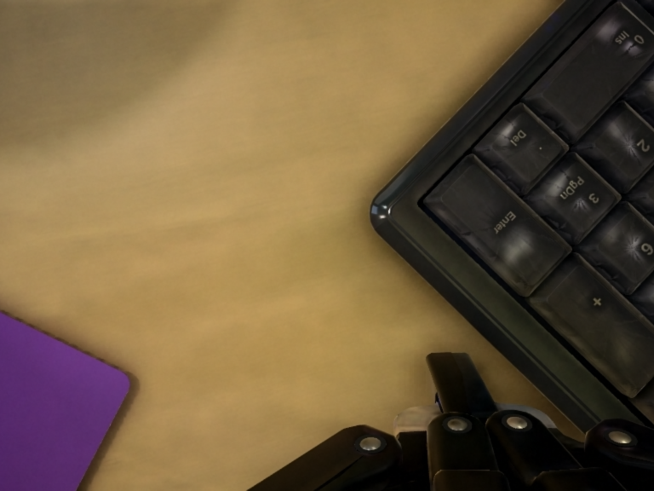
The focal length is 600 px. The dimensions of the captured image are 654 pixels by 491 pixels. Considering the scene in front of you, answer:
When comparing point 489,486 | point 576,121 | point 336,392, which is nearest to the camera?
point 489,486

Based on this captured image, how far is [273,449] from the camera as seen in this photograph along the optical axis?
177mm

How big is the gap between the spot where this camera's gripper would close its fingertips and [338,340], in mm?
33

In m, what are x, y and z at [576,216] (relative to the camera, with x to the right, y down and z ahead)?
(0.065, -0.008, 0.155)

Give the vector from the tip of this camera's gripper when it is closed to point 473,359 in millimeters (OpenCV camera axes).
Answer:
(10, -5, 11)

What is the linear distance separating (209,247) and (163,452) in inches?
2.39

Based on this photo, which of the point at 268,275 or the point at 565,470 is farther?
the point at 268,275

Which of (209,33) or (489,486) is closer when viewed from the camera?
(489,486)

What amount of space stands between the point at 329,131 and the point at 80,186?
0.238 ft

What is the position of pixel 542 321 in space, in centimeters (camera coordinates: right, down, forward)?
(5.9, 2.1, 16.3)

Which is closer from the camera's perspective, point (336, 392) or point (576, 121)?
point (576, 121)

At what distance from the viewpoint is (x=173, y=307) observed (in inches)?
6.86

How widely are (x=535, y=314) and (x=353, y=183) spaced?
0.062m

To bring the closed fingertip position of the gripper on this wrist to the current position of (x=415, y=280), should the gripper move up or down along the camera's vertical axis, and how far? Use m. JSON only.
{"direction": "up", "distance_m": 0.028}

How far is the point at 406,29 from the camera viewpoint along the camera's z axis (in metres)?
0.175

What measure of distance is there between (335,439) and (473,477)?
0.099ft

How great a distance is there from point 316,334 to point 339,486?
0.241ft

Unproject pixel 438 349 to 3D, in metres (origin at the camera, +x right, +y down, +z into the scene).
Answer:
(0.033, 0.031, 0.178)

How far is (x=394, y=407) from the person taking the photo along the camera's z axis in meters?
0.178

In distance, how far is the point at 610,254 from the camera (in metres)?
0.154

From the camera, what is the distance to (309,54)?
0.570 ft

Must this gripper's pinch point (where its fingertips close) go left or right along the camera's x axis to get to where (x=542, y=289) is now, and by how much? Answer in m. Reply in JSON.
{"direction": "right", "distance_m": 0.023}

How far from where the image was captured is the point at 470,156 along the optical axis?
15.8cm

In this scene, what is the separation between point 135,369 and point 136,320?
0.047ft

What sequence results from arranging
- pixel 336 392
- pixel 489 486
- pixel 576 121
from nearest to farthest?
pixel 489 486 → pixel 576 121 → pixel 336 392

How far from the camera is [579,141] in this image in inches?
6.27

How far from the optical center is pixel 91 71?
17.1 centimetres
